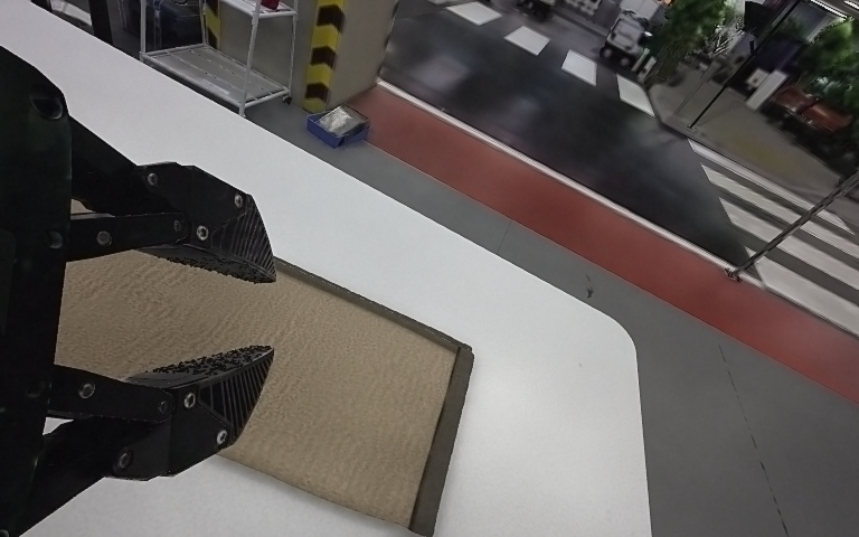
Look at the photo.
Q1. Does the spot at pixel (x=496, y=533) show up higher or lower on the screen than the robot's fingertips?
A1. lower

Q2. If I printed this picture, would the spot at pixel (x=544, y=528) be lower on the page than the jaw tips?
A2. yes

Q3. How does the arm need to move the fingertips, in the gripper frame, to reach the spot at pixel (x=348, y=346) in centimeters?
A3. right by 0.3; down by 2.5; forward by 13.8

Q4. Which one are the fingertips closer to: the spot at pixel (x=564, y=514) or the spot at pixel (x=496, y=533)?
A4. spot at pixel (x=496, y=533)

